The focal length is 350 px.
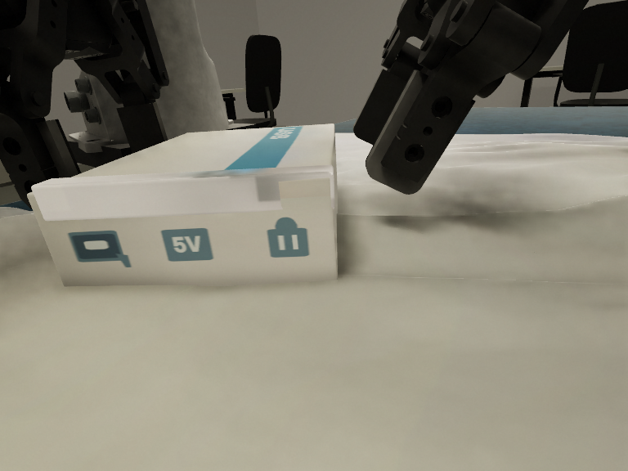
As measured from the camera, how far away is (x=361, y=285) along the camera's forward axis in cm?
11.1

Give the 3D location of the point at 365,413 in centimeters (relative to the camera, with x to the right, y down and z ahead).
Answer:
(1.1, 3.7, 7.4)

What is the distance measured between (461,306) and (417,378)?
0.028 metres

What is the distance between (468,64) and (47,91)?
14.7 centimetres

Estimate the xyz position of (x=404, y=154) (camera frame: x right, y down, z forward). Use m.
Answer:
(0.030, -0.027, 0.116)

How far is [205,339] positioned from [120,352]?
0.022 m

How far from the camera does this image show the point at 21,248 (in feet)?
0.543

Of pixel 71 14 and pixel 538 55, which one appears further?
pixel 71 14

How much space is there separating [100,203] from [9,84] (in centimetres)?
5.8

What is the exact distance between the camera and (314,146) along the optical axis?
14.9 cm

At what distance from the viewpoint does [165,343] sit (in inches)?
3.69

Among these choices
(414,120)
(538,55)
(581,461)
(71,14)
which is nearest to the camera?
(581,461)

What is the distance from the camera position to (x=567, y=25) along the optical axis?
84 mm

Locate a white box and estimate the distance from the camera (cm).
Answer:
(173,196), 10.7 cm

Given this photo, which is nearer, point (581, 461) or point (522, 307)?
point (581, 461)

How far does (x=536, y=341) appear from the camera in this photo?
89 millimetres

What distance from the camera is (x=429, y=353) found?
88 mm

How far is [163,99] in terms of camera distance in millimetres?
354
